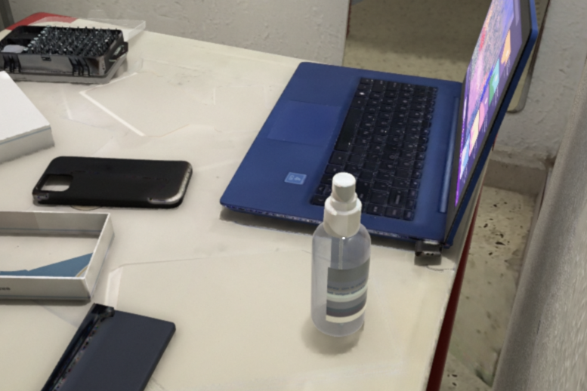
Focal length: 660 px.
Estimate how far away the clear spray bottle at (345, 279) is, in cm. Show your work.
Real size ≈ 4.5 cm
Endpoints: (311, 279), (368, 279)
Size in pixels = 368 - 311 = 57 px
Distance = focal length × real size / size in pixels = 660 × 4.5 / 57 = 52.1 cm
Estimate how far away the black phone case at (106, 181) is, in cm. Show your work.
Real size ≈ 16.4 cm
Endpoints: (39, 179), (188, 185)
Size in pixels = √((188 - 39)² + (185 - 179)²) = 149 px
Distance = focal length × real size / size in pixels = 660 × 16.4 / 149 = 72.6 cm
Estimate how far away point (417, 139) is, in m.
0.767
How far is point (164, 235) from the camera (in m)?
0.643
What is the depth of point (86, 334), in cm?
52.9
